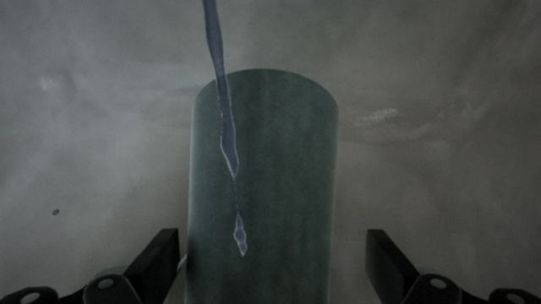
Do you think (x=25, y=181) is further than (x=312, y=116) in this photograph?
Yes

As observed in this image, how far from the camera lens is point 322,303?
0.113m

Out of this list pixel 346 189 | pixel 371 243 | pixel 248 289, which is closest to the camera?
pixel 248 289

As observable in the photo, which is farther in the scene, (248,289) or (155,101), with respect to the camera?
(155,101)

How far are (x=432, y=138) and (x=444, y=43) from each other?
0.226 feet

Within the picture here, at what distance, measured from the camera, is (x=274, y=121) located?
0.128m

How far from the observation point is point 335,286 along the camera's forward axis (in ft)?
0.522

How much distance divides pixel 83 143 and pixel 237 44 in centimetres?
14.4

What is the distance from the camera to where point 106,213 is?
188 millimetres

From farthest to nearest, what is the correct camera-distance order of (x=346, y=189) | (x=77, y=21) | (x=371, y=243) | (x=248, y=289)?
(x=77, y=21)
(x=346, y=189)
(x=371, y=243)
(x=248, y=289)

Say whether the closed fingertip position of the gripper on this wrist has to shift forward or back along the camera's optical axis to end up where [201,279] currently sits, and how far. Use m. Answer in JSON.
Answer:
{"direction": "back", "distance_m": 0.035}

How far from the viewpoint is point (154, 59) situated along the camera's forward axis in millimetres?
235

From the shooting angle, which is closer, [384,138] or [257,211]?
[257,211]

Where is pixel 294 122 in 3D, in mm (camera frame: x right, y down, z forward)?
(11, -14, 131)

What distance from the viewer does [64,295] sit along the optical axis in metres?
0.156

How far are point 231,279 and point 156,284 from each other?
0.028 metres

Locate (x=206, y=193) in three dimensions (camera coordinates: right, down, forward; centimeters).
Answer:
(-2.7, 1.8, 12.4)

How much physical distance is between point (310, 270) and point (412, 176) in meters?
0.133

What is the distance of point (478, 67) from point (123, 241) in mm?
264

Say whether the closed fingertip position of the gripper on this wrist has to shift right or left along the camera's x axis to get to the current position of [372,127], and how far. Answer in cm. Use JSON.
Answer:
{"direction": "right", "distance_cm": 8.1}

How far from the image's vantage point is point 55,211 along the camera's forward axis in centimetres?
18.7

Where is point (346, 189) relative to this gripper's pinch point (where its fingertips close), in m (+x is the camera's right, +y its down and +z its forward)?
(0.053, -0.016, 0.055)

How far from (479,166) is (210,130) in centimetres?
18.2

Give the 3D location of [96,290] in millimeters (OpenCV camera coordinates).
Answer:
(-50, 40, 84)

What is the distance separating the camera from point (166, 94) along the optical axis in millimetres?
245

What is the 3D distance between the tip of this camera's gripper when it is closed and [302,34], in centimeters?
14.3

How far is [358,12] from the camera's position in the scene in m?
0.194
